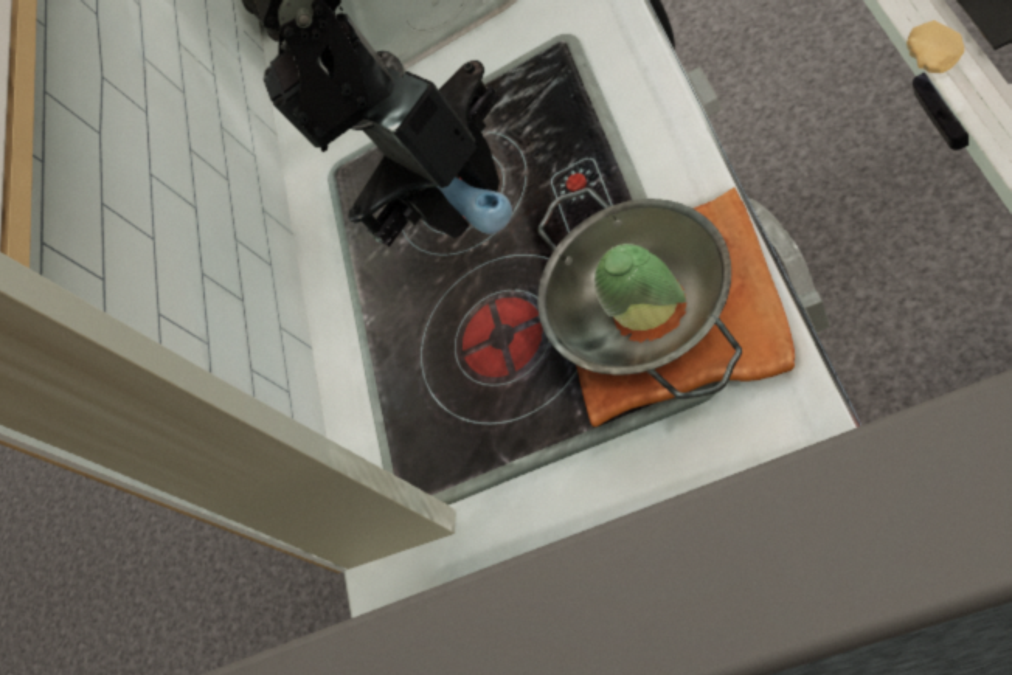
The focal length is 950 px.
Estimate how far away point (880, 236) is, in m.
1.125
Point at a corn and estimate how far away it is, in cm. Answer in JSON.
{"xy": [624, 290], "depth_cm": 46.3}
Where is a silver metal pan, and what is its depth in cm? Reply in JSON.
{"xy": [595, 331], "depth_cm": 50.7}
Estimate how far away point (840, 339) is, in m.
1.102
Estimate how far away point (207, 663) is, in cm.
137.0
